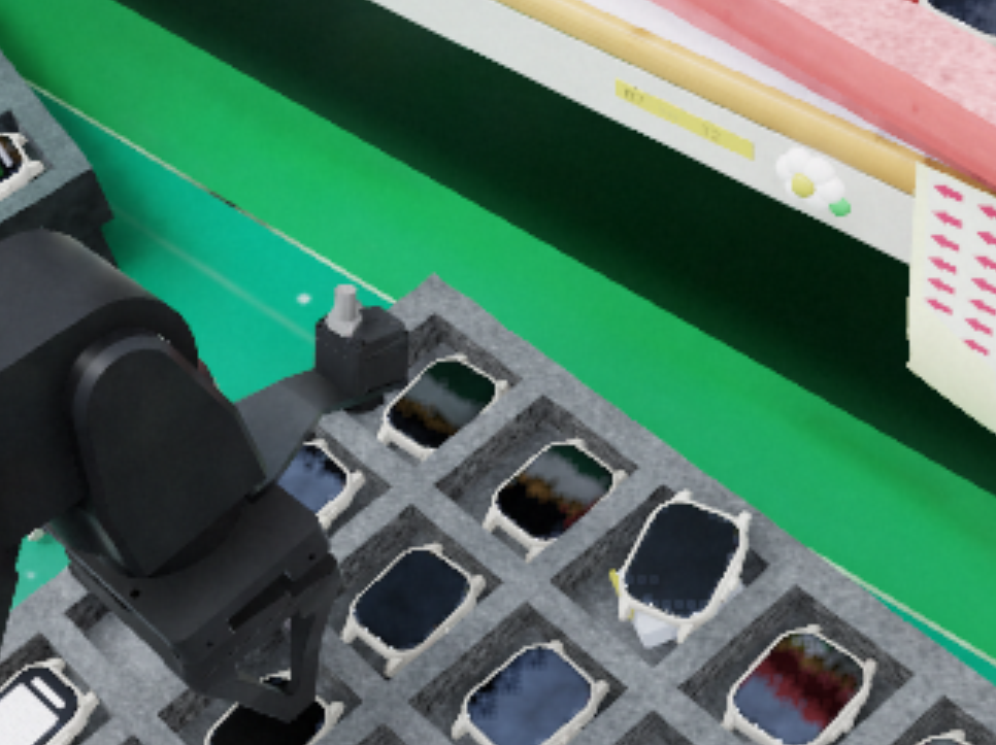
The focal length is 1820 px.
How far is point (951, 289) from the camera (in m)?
0.576
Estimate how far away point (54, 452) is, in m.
0.546
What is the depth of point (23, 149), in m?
0.934
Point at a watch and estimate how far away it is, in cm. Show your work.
Position in the image: (811, 697)
Opposite edges: (760, 744), (840, 647)
Apparent size = sqrt((840 - 760)^2 + (744 - 647)^2) = 126 px
Real size: about 4.8 cm
Distance = focal length * real size / apparent size = 1820 * 4.8 / 126 = 69.3 cm
